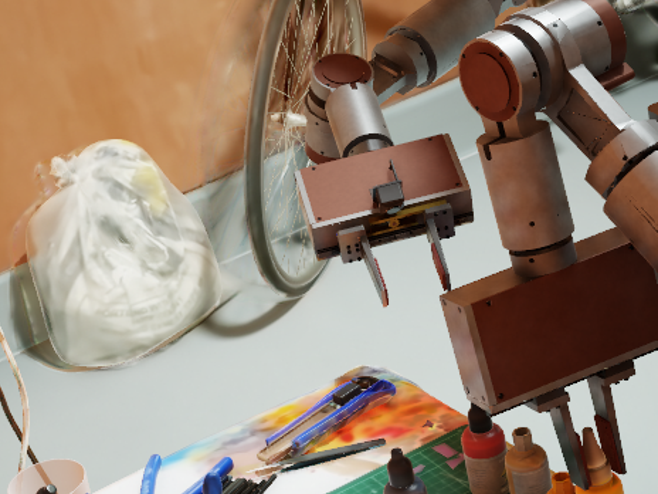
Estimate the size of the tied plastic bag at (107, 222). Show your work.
Real size ≈ 36.4 cm
Endpoints: (83, 150), (150, 350)
Size in pixels = √((150 − 83)² + (350 − 150)²) = 211 px
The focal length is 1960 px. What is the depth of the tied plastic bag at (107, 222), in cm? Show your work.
Depth = focal length × real size / size in pixels = 1960 × 36.4 / 211 = 338.1 cm
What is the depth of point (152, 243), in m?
3.373
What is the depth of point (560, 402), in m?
1.396
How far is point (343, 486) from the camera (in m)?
1.668
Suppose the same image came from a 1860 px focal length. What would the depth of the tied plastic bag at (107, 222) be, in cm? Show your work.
Depth = focal length × real size / size in pixels = 1860 × 36.4 / 211 = 320.9 cm
